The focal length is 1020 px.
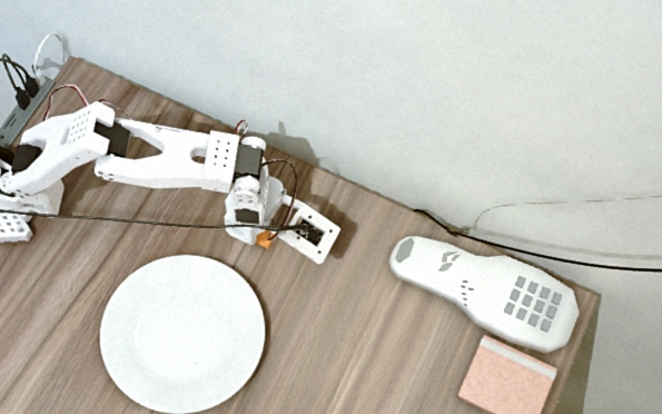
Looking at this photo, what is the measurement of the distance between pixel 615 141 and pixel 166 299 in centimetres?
49.9

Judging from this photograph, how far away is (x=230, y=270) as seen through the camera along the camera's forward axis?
110.7 cm

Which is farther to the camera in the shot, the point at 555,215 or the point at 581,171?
the point at 555,215

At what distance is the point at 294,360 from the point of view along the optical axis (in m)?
1.090

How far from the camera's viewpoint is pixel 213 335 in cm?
109.0

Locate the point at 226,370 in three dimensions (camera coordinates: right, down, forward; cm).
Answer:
(-11.0, 17.1, 107.1)

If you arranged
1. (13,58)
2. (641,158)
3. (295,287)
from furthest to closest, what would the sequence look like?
(13,58) > (295,287) > (641,158)

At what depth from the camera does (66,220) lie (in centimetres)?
114.3

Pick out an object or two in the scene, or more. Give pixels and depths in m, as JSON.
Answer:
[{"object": "white plate", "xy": [213, 334], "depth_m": 1.091}, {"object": "notebook", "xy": [485, 383], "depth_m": 1.083}, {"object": "remote control", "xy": [470, 279], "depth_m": 1.118}]

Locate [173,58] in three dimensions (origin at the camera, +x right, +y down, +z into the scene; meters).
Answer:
(-0.179, -0.168, 1.148)

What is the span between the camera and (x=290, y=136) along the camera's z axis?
117.8 centimetres

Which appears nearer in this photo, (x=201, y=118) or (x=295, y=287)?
(x=295, y=287)

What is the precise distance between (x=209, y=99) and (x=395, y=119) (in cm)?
26.0

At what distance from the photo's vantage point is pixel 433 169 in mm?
1094

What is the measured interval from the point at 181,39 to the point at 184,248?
0.231 metres

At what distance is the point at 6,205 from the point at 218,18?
12.39 inches

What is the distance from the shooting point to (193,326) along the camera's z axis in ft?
3.587

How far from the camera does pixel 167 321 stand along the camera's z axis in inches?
43.08
